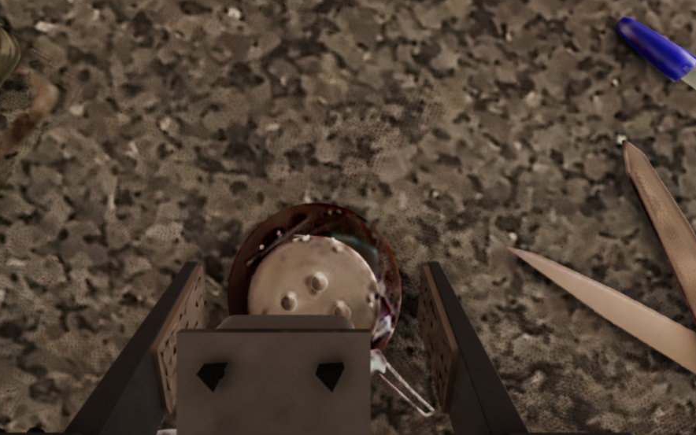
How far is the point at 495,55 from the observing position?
196 mm

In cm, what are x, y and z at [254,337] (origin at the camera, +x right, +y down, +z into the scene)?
(-1.3, 1.7, 6.2)

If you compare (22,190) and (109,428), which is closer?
(109,428)

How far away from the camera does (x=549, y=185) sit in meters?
0.194

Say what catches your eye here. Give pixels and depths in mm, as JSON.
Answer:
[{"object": "scissors", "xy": [690, 346], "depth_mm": 186}, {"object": "pin holder", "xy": [352, 278], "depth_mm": 161}]

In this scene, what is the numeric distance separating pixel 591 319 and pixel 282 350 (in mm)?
173

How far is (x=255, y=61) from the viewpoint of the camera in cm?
19.2

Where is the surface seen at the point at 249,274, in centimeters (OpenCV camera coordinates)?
(-4.1, 2.3, 18.4)

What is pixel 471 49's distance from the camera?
19.6 centimetres

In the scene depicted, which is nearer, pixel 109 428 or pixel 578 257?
pixel 109 428

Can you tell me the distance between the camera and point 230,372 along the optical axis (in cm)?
6.2

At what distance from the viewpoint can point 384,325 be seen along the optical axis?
7.19 inches

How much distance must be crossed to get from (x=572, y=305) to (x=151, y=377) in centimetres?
16.4

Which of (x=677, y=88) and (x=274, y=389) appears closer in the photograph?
(x=274, y=389)

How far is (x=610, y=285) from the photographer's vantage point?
0.631 ft

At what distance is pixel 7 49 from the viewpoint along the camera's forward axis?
181mm

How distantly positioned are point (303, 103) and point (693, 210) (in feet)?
0.569

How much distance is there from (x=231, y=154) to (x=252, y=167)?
0.036 ft
